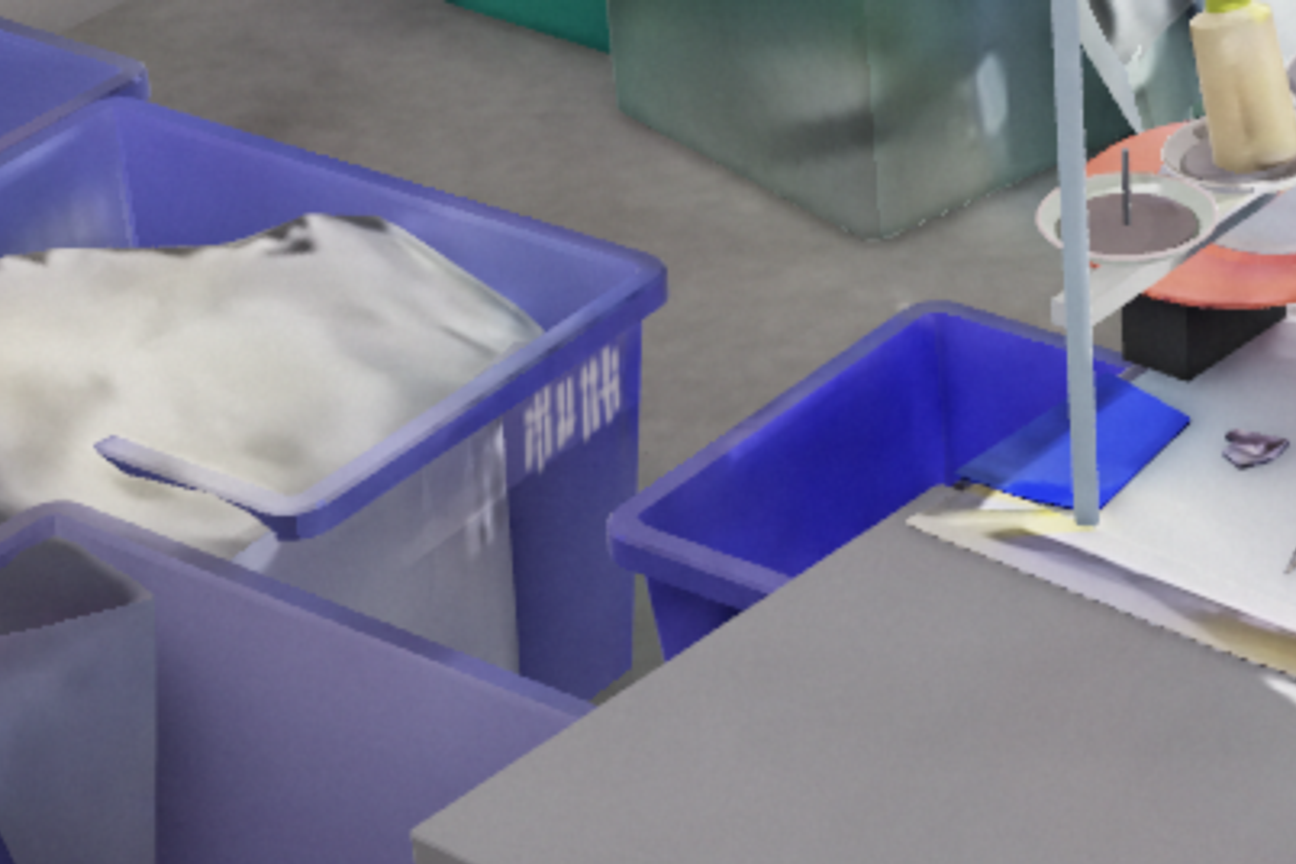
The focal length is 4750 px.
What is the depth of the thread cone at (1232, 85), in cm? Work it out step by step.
Actual size: about 6.0 cm
Edges: (1203, 91), (1285, 76)
Size in the image = sqrt((1285 - 1203)^2 + (91 - 76)^2) = 83 px
Depth = focal length * actual size / size in the image = 4750 * 6.0 / 83 = 343.4 cm
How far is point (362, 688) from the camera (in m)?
3.902
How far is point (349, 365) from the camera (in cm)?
426.5
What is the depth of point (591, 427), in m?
4.436
